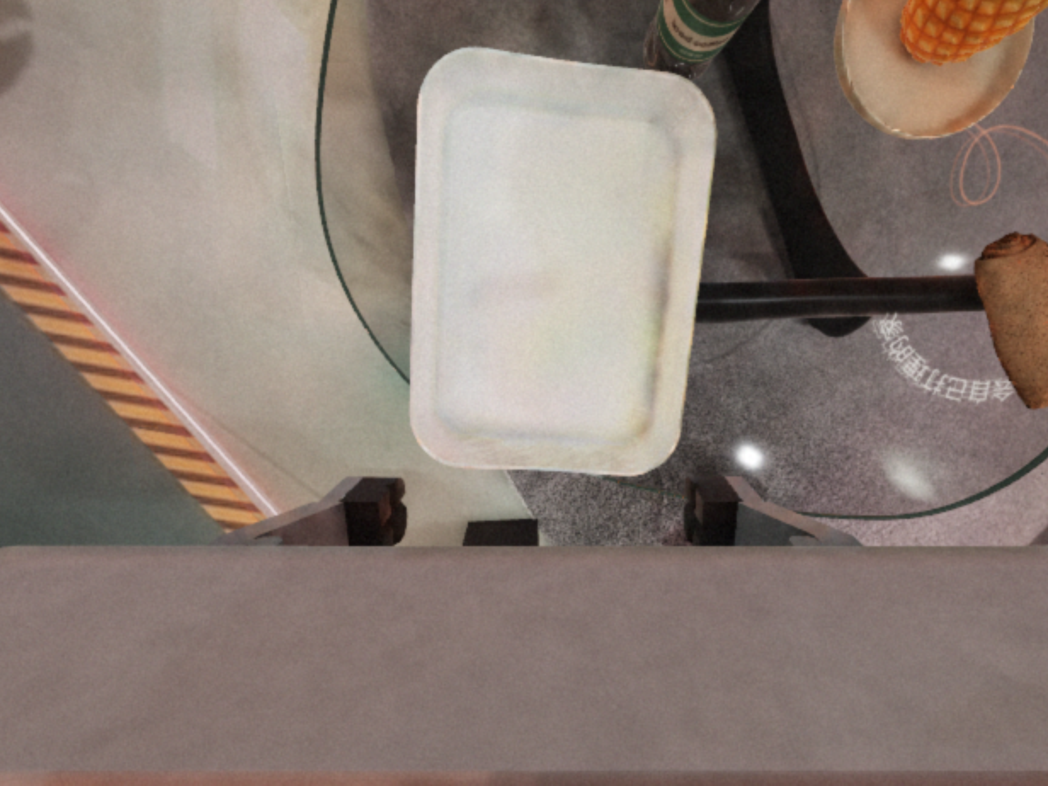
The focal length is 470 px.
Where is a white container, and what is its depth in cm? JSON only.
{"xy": [609, 237], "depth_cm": 47.7}
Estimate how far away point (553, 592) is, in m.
0.066
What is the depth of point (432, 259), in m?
0.446
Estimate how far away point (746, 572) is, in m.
0.070
